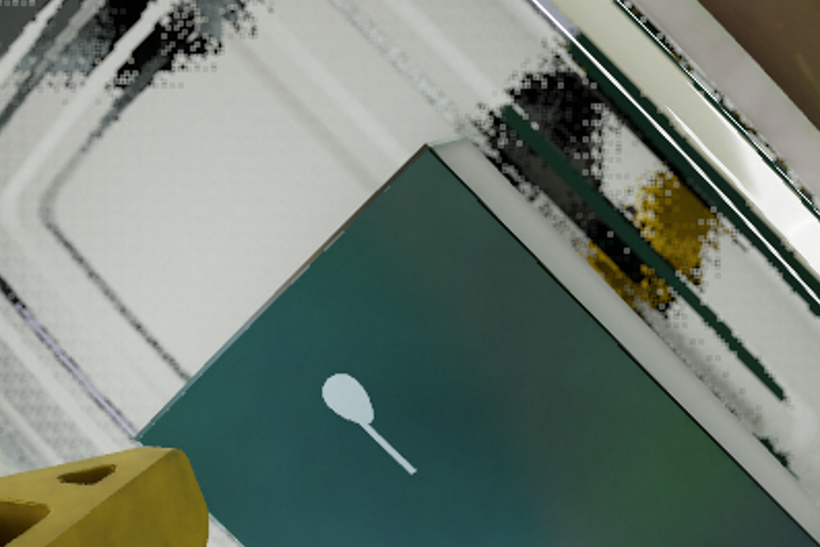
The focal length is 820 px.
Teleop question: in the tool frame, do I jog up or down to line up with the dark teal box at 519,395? Down.
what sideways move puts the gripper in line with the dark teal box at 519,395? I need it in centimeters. Left by 0.7 centimeters.
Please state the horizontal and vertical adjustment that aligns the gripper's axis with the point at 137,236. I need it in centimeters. Left by 11.8 centimeters; down by 3.6 centimeters.
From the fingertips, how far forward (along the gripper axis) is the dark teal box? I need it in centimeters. 4.6 centimeters.
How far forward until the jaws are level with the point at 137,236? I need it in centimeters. 12.6 centimeters.
